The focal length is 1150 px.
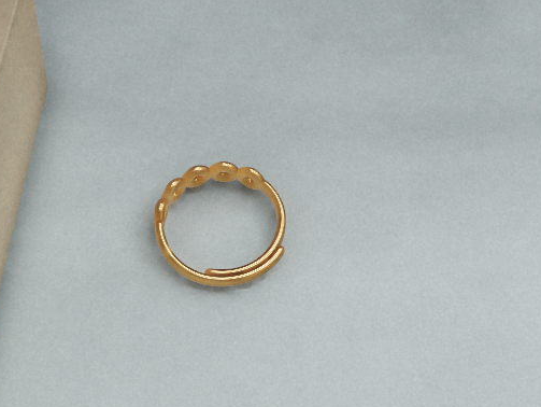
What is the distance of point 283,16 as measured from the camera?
219mm

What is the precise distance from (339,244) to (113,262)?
0.036 m

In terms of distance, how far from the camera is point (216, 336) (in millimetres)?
179

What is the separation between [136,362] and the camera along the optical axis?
176 millimetres

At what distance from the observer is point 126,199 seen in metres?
0.194

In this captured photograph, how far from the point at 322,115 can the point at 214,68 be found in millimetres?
22

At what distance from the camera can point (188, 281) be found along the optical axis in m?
0.184

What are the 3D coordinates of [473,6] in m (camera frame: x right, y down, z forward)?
(0.039, -0.038, 0.222)

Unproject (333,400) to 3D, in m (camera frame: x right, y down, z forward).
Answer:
(0.009, 0.029, 0.172)

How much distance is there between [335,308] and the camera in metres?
0.182

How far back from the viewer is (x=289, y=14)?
0.721ft

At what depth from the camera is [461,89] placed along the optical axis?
0.209m

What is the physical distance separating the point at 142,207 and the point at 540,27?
0.085 meters

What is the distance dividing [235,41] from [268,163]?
1.15 inches

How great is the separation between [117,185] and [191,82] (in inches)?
1.02

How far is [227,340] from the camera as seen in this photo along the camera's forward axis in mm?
178

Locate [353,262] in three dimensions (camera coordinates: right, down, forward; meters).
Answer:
(0.013, 0.010, 0.187)
